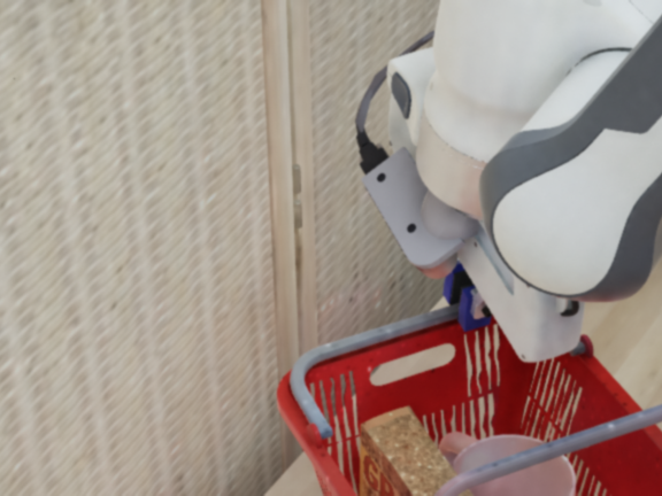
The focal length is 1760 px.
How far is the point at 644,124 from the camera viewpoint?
2.644 feet

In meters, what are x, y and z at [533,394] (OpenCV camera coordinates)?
(0.136, 0.099, 1.179)

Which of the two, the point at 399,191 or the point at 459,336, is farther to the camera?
the point at 459,336

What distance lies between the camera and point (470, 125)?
38.36 inches

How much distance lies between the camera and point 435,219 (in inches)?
41.63

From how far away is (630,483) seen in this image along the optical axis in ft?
3.568

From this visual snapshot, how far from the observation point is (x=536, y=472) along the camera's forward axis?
1.135 meters

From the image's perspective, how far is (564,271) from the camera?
34.21 inches

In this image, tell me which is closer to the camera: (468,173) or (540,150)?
(540,150)

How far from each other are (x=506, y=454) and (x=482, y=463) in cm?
1.7

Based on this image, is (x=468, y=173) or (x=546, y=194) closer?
(x=546, y=194)

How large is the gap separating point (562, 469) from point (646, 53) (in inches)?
15.51

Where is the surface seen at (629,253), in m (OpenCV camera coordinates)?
(0.146, 0.003, 0.855)

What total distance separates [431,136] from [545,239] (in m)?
0.159

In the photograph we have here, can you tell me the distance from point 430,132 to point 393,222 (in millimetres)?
94

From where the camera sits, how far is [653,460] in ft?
3.489

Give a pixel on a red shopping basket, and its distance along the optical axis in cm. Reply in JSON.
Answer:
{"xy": [603, 408], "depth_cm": 110.6}

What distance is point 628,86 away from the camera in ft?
2.635
